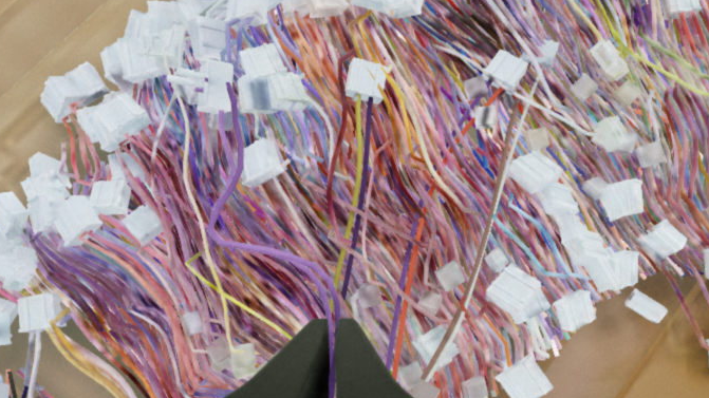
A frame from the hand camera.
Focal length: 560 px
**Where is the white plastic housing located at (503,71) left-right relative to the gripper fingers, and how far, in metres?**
It's 0.045m to the right.

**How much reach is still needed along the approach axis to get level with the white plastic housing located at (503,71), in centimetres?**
About 8.0cm along the axis.

